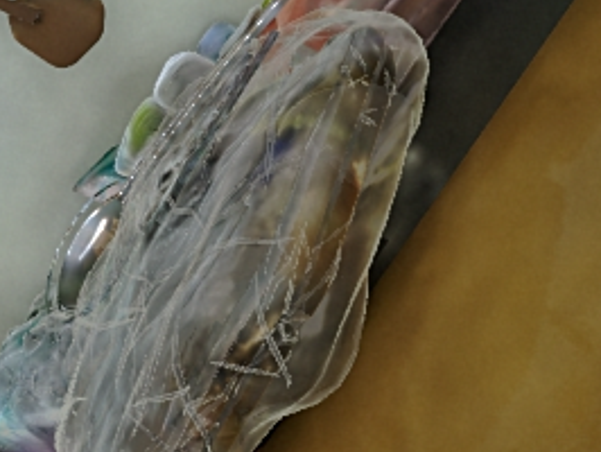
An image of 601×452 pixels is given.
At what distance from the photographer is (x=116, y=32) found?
2.249ft

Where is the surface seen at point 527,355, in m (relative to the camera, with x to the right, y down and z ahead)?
(0.162, 0.091, 0.373)

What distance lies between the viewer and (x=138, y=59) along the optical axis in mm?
709

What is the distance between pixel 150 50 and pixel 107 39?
0.06 metres

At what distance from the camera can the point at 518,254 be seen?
422mm

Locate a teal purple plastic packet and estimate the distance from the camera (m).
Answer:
[25,383], 0.567 m

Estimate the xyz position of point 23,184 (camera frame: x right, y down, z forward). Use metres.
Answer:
(-0.385, -0.067, 0.723)

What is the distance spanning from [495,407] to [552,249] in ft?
0.42

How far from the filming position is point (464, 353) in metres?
0.42

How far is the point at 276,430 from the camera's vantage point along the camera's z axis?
1.957ft

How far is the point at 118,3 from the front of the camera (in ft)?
2.20

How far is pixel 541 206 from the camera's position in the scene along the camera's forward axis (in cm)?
42.2

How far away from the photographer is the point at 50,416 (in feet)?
1.91
